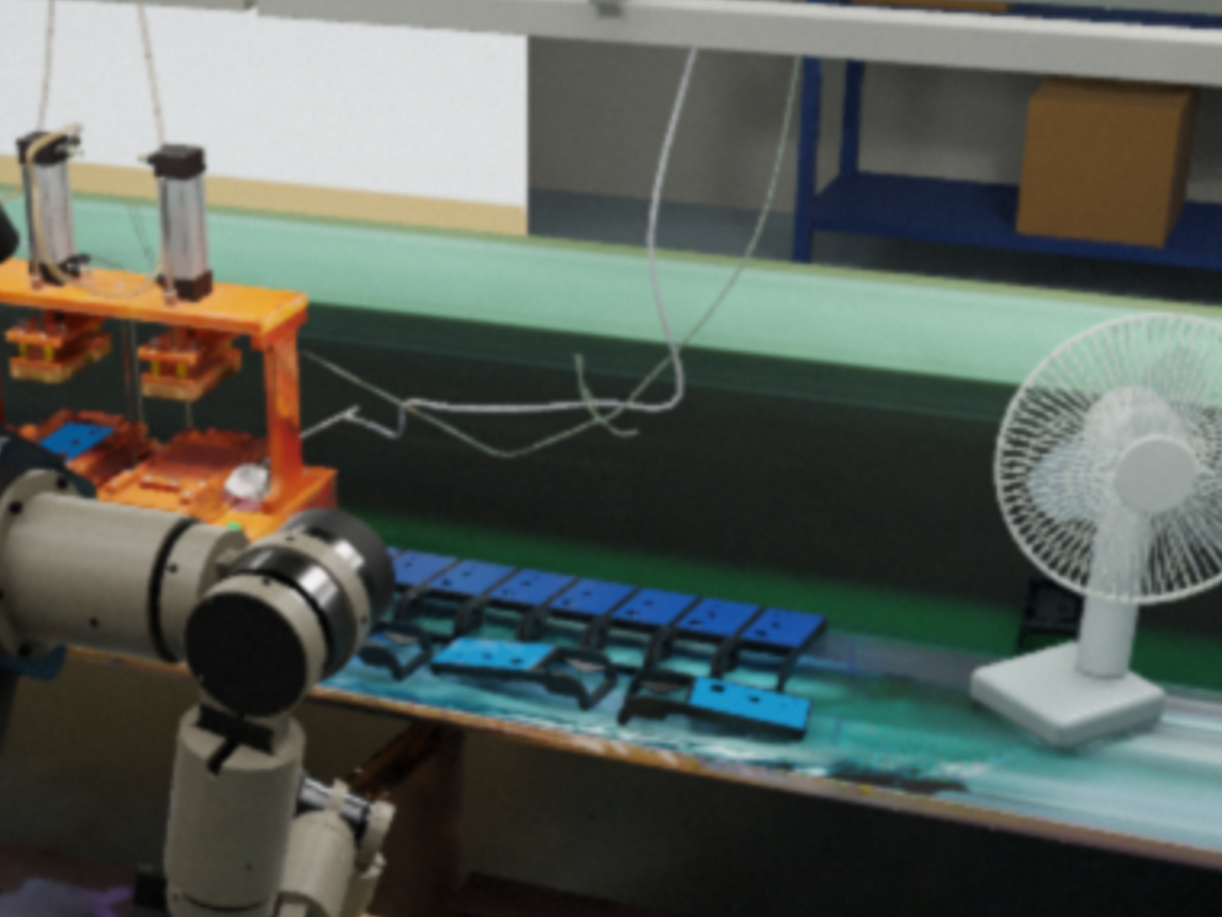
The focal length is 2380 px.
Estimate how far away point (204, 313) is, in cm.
271.2
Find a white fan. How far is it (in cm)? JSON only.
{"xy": [1117, 699], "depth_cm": 252.7}
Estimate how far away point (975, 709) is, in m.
2.60
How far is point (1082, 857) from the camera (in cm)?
371.6
